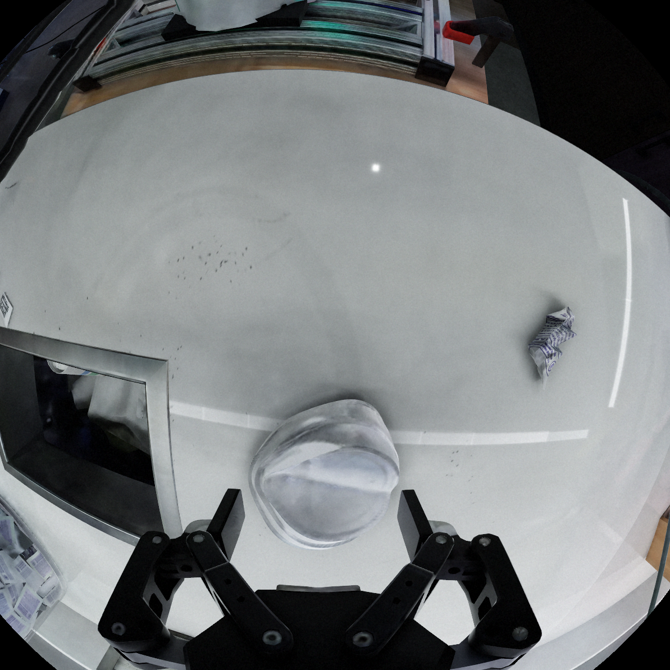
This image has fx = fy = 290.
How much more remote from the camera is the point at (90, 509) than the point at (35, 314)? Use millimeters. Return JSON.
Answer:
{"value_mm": 27}
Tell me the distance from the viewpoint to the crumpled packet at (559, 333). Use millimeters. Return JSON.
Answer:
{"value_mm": 146}
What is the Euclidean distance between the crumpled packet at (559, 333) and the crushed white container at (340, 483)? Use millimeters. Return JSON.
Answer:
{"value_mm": 163}
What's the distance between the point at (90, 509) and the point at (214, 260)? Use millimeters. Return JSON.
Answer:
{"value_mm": 273}
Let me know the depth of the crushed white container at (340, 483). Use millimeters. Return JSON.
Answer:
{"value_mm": 159}
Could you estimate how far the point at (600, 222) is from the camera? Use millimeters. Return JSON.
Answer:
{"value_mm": 155}
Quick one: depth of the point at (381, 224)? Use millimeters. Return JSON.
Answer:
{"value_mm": 153}
